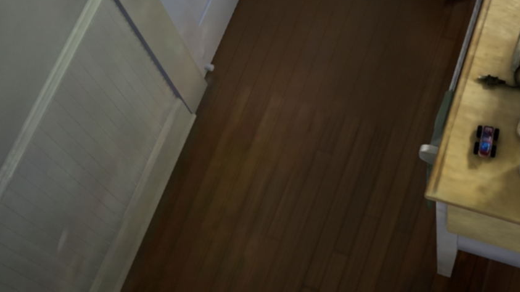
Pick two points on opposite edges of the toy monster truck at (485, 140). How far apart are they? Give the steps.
Physical span ≈ 7.4 cm
Edge pixels: (483, 156), (488, 125)
Span in pixels = √((488 - 483)² + (156 - 125)²) = 31 px
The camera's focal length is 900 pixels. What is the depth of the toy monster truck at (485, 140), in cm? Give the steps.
Distance = focal length × physical span / span in pixels = 900 × 7.4 / 31 = 214.8 cm
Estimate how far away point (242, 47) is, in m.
3.266
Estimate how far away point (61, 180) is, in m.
2.418
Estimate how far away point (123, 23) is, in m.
2.516
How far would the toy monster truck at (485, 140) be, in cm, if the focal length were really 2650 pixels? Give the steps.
Distance = focal length × physical span / span in pixels = 2650 × 7.4 / 31 = 632.6 cm
